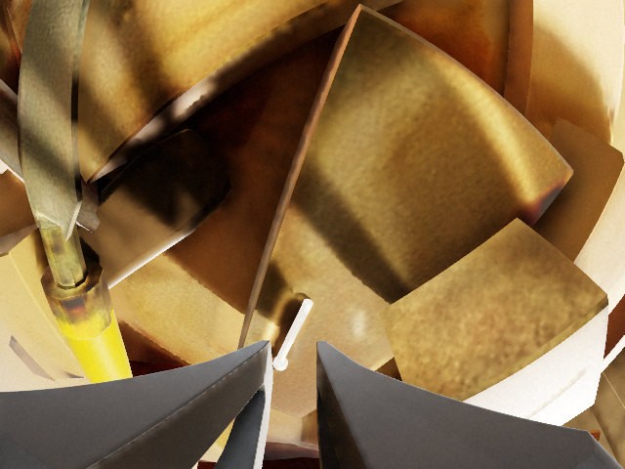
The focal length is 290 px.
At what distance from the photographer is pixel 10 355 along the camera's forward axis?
20.9 centimetres

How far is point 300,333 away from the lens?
0.286 feet

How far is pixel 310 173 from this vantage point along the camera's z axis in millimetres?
62

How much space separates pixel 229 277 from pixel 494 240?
4.57 inches

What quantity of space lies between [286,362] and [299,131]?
8.4 cm

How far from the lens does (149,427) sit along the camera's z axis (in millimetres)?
19

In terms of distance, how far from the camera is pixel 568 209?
69 millimetres

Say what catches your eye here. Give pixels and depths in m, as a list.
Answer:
- chisel [58, 213]: 0.068 m
- bolt [280, 360]: 0.090 m

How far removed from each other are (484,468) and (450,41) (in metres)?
0.123

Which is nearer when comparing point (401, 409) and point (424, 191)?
point (401, 409)

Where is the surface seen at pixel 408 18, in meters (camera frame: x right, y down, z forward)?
(0.036, -0.080, 0.081)

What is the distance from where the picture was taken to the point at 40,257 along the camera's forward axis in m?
0.107

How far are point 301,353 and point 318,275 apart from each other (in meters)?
0.034

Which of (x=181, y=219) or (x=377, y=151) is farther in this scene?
(x=181, y=219)

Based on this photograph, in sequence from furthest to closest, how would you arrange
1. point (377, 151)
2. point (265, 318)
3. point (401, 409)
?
point (265, 318), point (377, 151), point (401, 409)

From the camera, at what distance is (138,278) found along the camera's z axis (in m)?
0.137

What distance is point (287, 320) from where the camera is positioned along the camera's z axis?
8.4cm

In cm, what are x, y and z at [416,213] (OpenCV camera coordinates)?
(2.6, -0.5, 6.7)
